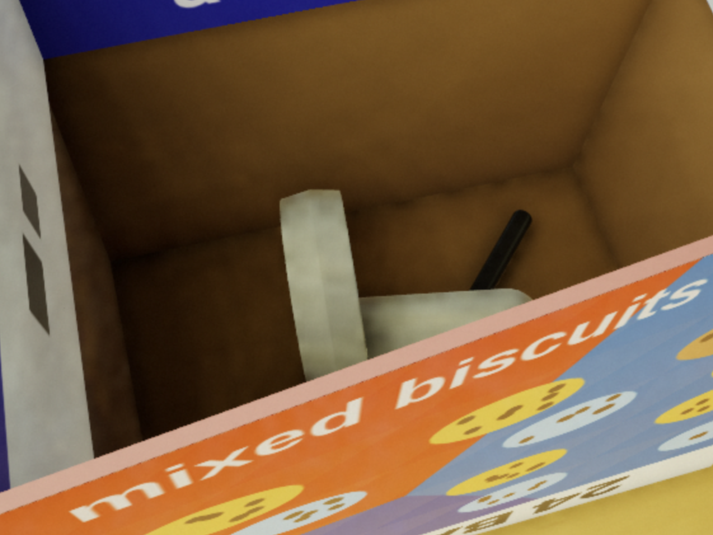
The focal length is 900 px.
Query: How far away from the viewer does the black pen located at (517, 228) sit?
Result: 41.8 centimeters, roughly.
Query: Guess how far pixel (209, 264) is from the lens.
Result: I'd estimate 41.2 centimeters.
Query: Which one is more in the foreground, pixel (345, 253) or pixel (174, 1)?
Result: Pixel (174, 1) is closer to the camera.
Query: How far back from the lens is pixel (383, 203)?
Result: Depth: 43.0 centimeters.
